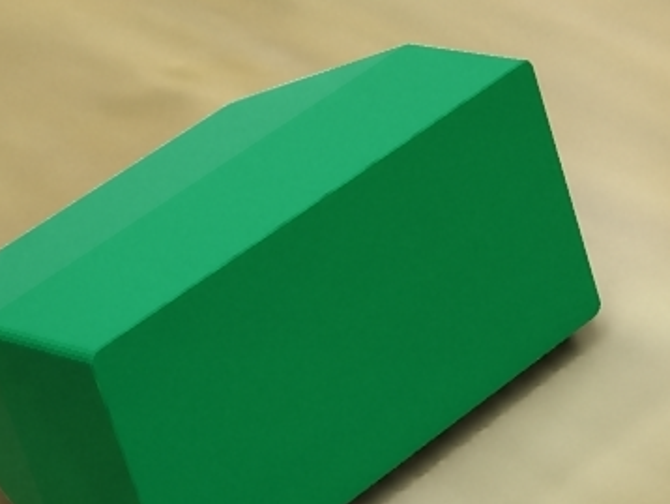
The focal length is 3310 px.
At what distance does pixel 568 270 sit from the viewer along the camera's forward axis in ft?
1.186

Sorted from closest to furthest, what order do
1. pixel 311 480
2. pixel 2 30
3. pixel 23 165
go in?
pixel 311 480, pixel 23 165, pixel 2 30

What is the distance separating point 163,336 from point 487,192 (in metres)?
0.045

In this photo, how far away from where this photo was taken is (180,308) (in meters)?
0.326

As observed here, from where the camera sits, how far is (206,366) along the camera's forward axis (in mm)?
329

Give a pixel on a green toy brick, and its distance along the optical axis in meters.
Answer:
(294,345), 0.336 meters

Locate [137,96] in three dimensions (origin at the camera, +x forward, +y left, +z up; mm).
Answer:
(431, 26, 20)

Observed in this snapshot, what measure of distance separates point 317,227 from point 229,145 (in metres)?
0.024

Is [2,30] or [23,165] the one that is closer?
[23,165]

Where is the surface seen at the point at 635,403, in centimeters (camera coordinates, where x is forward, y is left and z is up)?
(35.6, -3.2, -1.6)

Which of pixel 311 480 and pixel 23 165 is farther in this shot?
pixel 23 165

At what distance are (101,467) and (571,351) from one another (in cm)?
6.3

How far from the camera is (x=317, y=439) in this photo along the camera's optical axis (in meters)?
0.340

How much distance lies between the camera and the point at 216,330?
32.9 centimetres

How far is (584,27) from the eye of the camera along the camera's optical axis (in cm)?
42.7

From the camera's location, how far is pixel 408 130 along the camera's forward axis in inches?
13.57

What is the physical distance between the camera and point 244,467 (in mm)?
334

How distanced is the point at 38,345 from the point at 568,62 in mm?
116
